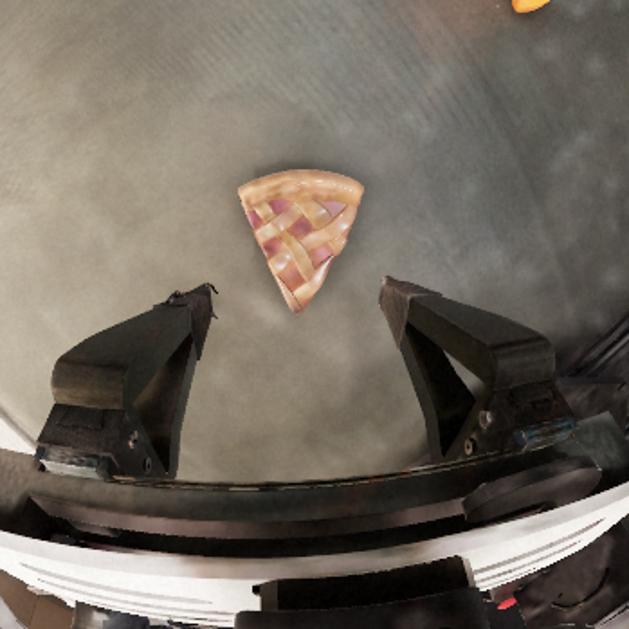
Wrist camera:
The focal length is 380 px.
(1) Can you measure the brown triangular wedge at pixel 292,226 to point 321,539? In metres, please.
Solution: 0.130 m.
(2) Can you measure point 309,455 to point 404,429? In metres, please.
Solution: 0.070 m.
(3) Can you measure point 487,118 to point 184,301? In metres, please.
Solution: 0.173 m.
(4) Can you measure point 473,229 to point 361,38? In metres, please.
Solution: 0.117 m.
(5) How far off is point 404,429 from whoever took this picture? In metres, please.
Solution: 0.263 m.
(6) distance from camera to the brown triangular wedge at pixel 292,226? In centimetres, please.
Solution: 17.0 cm.
